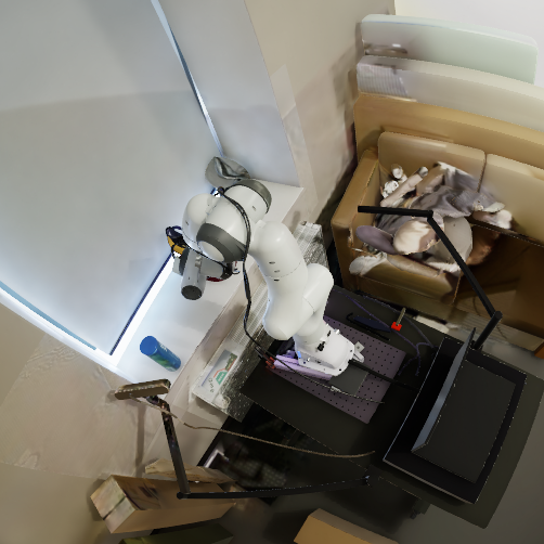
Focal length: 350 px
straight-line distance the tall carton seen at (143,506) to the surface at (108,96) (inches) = 59.0
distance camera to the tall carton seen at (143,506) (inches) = 35.8
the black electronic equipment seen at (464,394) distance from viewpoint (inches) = 38.5
